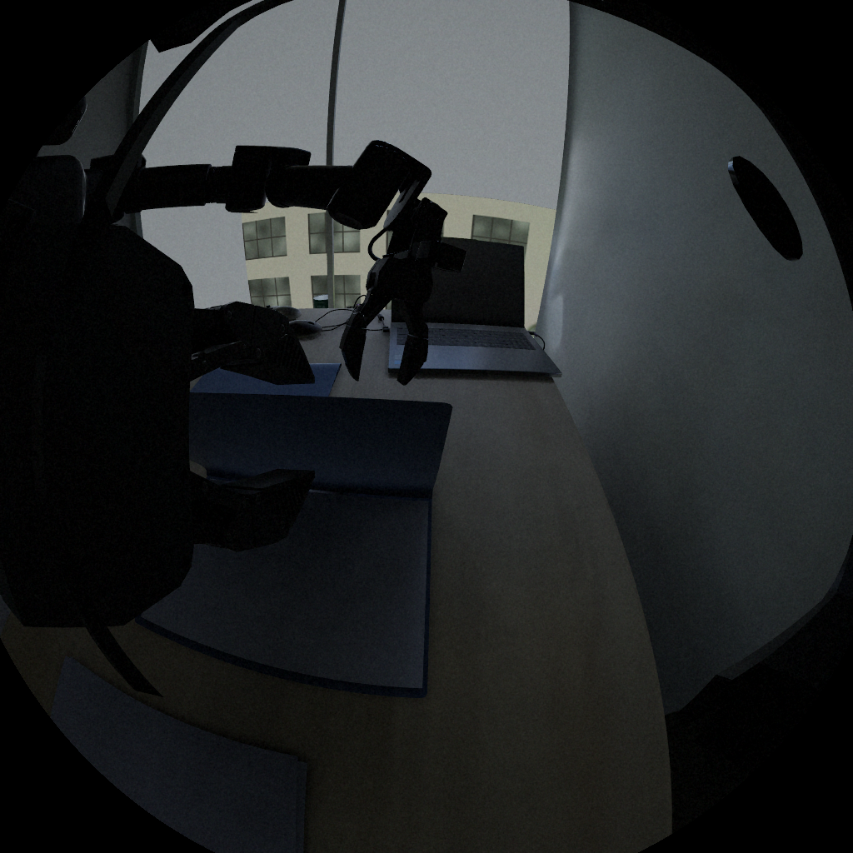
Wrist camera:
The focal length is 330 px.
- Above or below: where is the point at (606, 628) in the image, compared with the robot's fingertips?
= Below
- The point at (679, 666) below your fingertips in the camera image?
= Yes
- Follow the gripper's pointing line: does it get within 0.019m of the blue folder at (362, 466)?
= No
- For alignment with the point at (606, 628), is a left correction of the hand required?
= No
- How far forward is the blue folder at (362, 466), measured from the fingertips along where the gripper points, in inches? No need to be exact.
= 3
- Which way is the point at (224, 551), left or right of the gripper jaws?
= left
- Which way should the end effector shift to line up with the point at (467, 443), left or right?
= right
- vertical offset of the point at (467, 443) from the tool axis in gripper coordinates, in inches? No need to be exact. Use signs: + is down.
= 1
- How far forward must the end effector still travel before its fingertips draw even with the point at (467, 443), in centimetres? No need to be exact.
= 27
